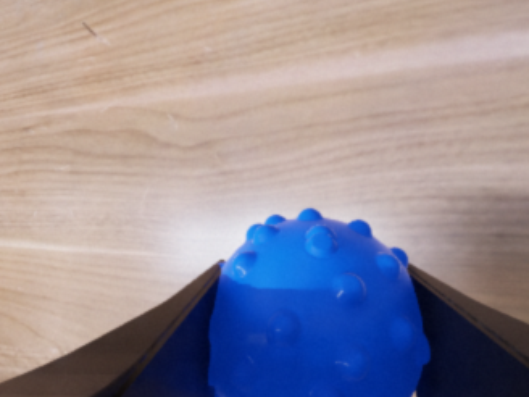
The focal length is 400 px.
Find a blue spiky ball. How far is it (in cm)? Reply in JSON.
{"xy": [305, 286], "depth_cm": 8.7}
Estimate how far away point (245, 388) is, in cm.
8.4
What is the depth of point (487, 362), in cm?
6.6
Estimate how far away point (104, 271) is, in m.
0.29
